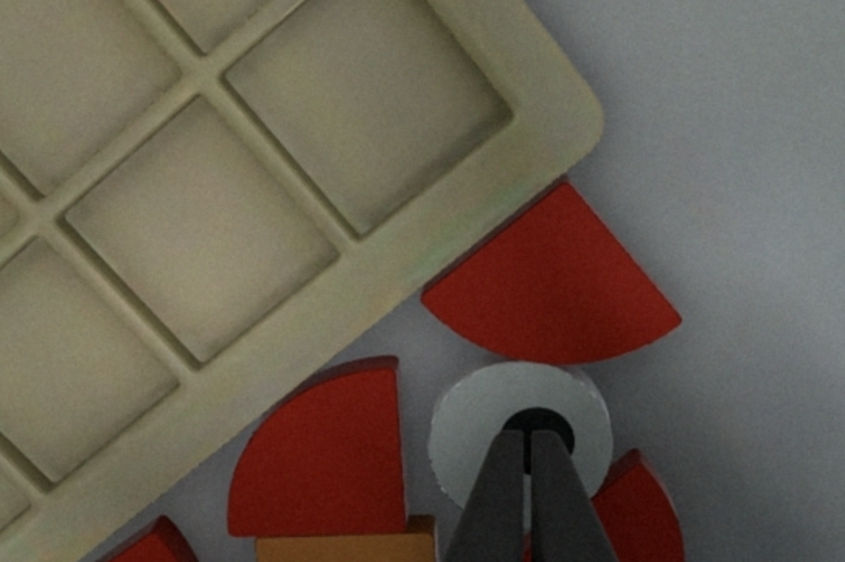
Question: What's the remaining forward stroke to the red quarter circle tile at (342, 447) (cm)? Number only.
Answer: 0.7

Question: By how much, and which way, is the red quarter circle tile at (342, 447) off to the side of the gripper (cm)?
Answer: 2.5 left

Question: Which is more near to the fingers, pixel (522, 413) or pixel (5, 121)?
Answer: pixel (522, 413)

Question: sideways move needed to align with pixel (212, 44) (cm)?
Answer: 3.8 left

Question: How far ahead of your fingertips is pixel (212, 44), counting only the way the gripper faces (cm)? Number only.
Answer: 2.7

